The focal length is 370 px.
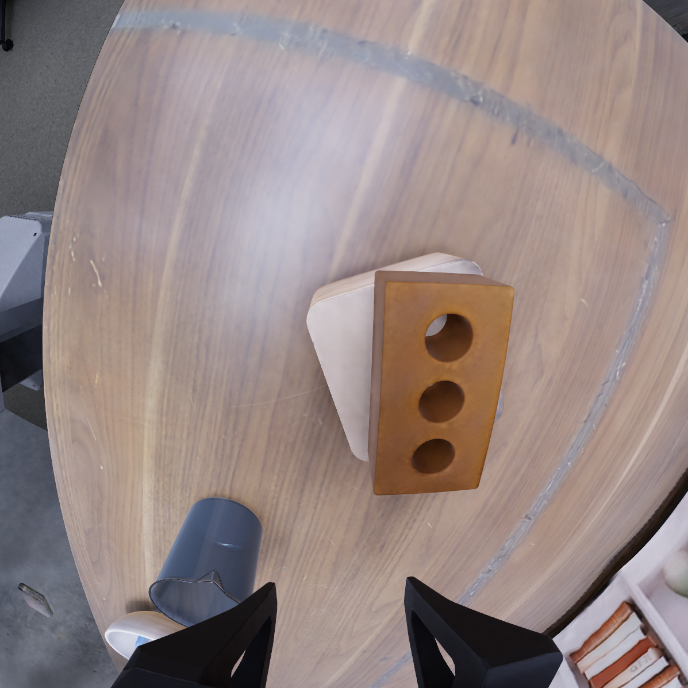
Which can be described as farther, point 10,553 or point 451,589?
point 10,553

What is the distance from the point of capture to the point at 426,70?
0.183 metres

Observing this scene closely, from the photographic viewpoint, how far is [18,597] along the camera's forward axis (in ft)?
1.886

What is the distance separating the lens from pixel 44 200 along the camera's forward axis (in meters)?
0.949

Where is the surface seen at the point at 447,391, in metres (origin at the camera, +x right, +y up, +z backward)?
(0.050, -0.023, -0.172)

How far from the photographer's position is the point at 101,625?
37.2 centimetres

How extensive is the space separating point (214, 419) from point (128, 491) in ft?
0.428

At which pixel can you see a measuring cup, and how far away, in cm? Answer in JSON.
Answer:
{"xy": [204, 553], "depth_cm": 21.0}

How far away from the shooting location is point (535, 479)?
0.919ft

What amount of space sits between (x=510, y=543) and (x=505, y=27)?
446 millimetres

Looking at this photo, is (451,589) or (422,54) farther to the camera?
(451,589)

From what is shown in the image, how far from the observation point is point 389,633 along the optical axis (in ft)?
1.162

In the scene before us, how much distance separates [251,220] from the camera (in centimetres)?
21.2

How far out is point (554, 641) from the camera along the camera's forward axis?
34.9cm

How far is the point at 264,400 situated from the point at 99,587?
1.308ft

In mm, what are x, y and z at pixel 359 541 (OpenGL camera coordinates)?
(14, -177, -294)

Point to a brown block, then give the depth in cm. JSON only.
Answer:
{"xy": [416, 433], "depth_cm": 15.5}

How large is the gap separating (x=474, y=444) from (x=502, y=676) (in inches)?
4.52

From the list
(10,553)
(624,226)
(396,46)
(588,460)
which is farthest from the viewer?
(10,553)
